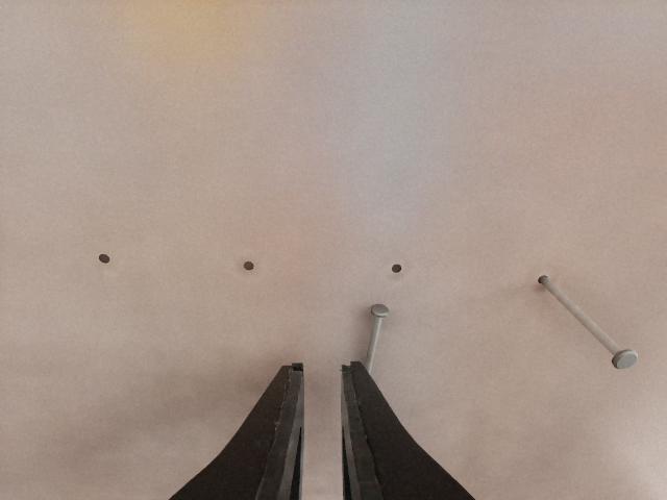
Are my fingertips within 2.3 inches of pixel (x=532, y=17)? Write 1 for yes and 0 for no.

0

gripper axis vs pixel (x=417, y=395): inside 0.8 inches? Write 1 for yes and 0 for no.

0

Is the target, pixel (x=63, y=329), left or right of where the fingers are?

Left

In the wrist-mounted camera's picture, how far above or below the tool's aim does pixel (x=63, y=329) appear (inches)?

0.4 inches up

